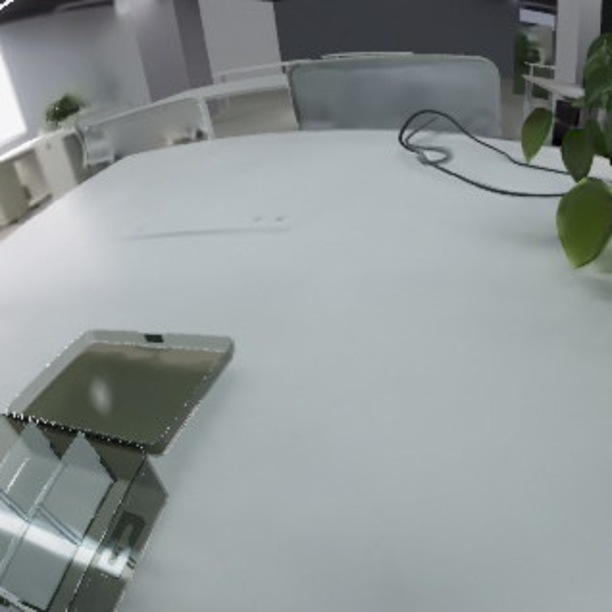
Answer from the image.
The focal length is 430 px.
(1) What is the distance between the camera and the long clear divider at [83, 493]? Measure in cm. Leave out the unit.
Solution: 23.2
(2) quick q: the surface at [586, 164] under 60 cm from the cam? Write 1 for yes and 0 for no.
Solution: 1
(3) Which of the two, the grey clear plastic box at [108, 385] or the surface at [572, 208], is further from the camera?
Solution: surface at [572, 208]
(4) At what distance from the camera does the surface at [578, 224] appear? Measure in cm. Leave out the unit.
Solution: 37.6
